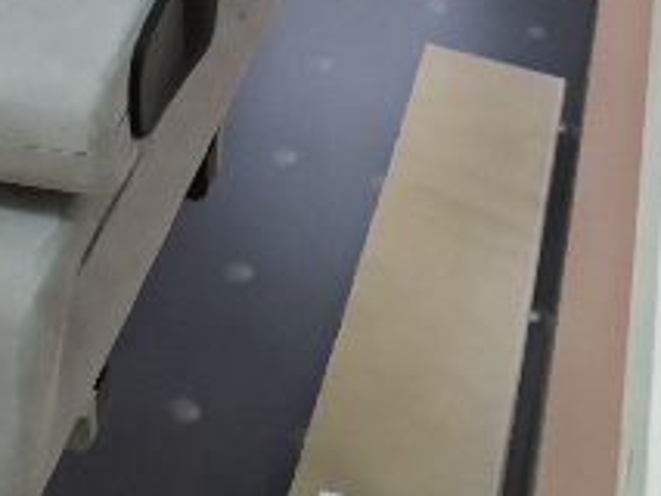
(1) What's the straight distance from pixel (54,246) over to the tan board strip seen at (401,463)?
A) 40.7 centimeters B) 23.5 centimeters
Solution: B
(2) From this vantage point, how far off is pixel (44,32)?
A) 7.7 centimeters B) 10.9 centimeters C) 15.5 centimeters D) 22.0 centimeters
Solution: C
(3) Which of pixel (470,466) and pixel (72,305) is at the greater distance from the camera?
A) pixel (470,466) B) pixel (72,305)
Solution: A
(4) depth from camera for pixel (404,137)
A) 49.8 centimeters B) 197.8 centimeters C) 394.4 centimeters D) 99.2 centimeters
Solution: A
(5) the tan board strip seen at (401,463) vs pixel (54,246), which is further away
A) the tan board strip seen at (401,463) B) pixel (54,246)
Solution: A
